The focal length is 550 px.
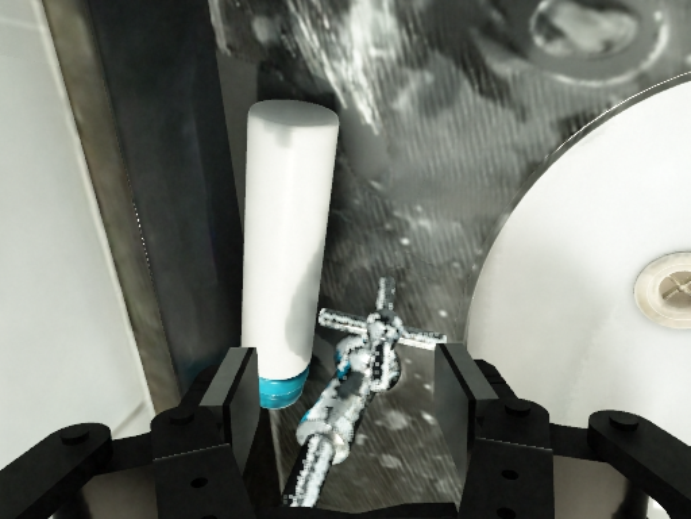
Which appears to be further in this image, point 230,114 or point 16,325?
point 230,114

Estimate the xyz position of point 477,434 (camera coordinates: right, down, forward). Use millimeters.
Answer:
(28, 37, 116)

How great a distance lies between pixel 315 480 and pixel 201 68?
194 mm

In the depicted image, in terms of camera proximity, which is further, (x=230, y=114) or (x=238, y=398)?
(x=230, y=114)

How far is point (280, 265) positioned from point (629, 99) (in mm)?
161

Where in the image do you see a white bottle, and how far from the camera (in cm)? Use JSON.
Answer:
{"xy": [305, 180], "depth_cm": 23.6}

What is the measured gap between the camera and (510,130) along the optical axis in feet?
0.75

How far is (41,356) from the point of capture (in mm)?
217

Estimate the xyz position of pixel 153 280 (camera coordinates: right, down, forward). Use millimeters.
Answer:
(-85, 9, 242)

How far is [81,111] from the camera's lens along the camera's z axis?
0.21 meters

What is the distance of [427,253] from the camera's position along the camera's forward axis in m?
0.27

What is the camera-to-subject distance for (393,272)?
0.927ft

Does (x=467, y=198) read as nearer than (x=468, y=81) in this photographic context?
No

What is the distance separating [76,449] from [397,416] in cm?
25.2

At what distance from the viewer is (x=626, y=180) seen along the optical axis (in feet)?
1.02

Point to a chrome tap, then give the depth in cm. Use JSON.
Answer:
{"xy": [331, 419], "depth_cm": 25.7}

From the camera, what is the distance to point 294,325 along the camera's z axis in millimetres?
279

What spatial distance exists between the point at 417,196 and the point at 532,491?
0.632 feet

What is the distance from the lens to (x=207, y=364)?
29.1cm
